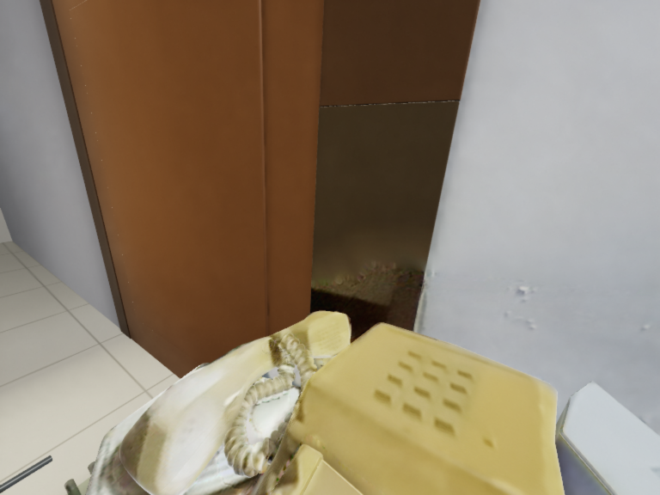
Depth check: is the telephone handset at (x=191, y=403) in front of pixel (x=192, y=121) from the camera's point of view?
Yes
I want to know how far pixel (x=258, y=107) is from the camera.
Approximately 34.2 cm
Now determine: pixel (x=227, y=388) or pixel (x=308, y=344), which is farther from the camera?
Pixel (x=308, y=344)
